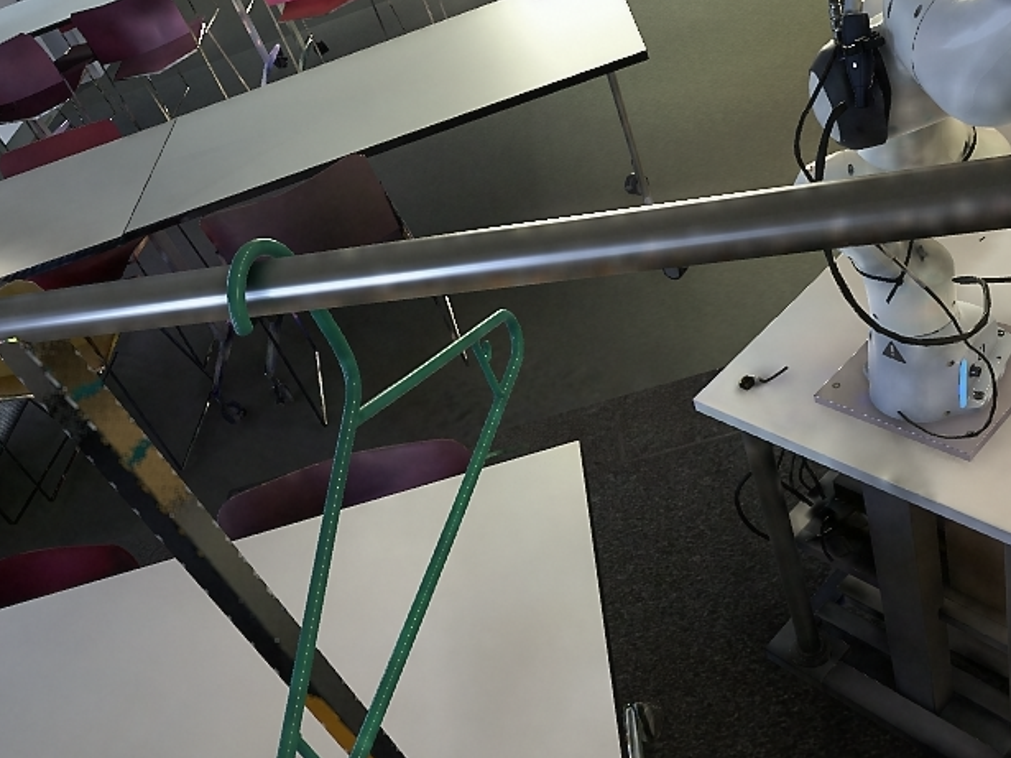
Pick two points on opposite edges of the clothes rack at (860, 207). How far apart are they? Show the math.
True size: about 2.5 cm
Edges: (830, 180), (839, 248)
Size in pixels = sqrt((839 - 830)^2 + (248 - 180)^2) = 69 px
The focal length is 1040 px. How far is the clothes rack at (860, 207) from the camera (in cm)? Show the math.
Depth = focal length * true size / size in pixels = 1040 * 2.5 / 69 = 37.7 cm
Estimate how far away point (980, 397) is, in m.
1.412
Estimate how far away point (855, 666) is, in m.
1.998
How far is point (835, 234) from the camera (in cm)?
38.3
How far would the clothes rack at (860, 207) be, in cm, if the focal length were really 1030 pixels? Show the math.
Depth = focal length * true size / size in pixels = 1030 * 2.5 / 69 = 37.3 cm
